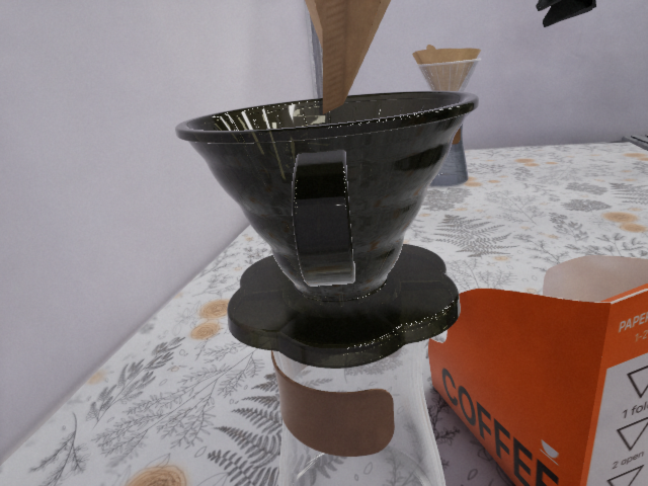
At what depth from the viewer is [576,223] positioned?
58.3 centimetres

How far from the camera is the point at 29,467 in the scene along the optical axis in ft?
0.941

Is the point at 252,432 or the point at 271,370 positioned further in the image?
the point at 271,370

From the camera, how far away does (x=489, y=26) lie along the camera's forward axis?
1.016 meters

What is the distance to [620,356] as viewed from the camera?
0.174m

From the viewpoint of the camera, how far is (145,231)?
1.460 ft

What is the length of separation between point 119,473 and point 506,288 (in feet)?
1.207

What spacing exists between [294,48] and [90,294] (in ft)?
2.512

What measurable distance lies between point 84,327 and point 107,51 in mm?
244

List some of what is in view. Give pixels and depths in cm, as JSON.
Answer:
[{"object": "dark dripper", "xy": [311, 208], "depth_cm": 10.1}, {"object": "brown coffee filter", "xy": [345, 55], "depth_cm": 14.9}]

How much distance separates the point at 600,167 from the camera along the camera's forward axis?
0.817 meters

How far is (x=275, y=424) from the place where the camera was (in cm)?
30.3

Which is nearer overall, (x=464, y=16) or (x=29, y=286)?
(x=29, y=286)

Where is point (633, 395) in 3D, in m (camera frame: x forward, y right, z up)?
(0.186, 0.131, -0.064)

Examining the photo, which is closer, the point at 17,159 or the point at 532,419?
the point at 532,419

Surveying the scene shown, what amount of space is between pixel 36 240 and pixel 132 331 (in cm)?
13.7

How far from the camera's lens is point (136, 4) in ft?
1.423

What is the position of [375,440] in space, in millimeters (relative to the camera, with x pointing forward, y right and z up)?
(177, 21, -80)
